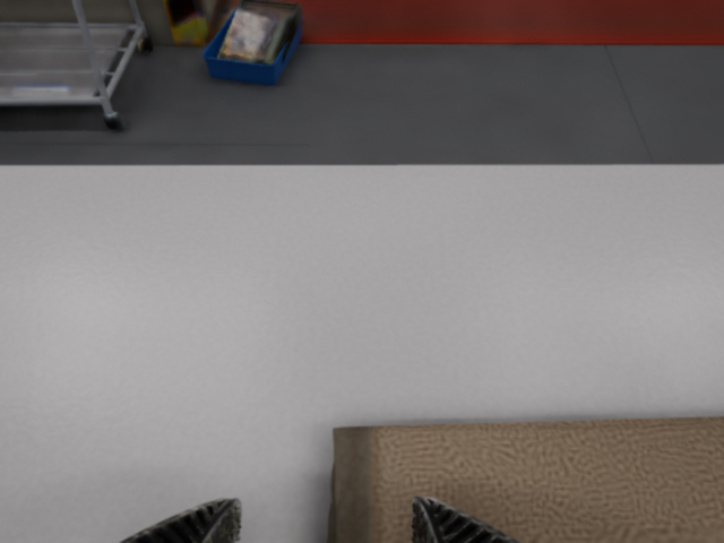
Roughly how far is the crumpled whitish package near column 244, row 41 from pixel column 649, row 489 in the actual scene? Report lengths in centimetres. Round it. 175 centimetres
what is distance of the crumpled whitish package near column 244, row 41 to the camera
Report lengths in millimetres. 1714 millimetres
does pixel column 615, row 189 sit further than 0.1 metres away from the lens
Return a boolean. true
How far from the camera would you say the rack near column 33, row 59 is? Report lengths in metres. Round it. 1.68 metres
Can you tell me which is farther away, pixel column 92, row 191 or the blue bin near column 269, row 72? the blue bin near column 269, row 72
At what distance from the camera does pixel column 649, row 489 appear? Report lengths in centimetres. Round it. 17 centimetres
